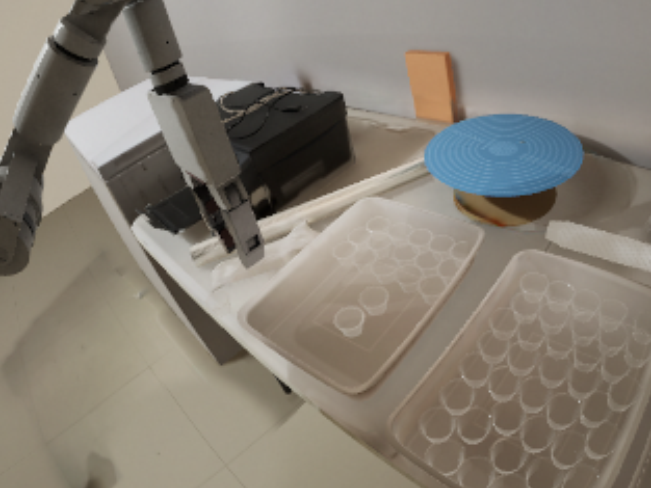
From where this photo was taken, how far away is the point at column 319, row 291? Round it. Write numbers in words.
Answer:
Seventy centimetres
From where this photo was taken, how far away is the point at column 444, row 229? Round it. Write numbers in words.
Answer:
Sixty-eight centimetres
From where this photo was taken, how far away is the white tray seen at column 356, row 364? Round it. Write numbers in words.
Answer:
Fifty-seven centimetres
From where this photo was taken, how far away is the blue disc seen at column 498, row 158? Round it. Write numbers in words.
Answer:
Seventy centimetres
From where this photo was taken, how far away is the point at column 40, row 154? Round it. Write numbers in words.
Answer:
Forty-five centimetres
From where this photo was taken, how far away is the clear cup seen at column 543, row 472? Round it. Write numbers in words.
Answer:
Thirty-eight centimetres
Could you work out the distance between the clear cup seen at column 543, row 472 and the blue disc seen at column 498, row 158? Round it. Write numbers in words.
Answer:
Fifty-two centimetres
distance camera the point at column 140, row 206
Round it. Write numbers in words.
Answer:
One hundred fifteen centimetres
